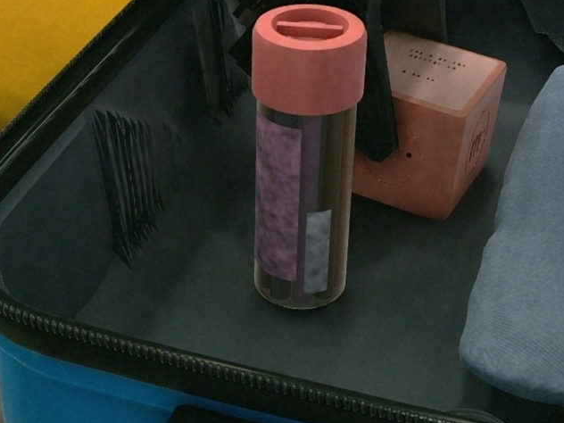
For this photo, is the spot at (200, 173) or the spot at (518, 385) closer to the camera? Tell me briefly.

That's the spot at (518, 385).

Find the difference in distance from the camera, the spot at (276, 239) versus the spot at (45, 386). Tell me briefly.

About 11.9 cm further away.

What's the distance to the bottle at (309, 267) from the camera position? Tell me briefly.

It's roughly 50.4 cm from the lens.

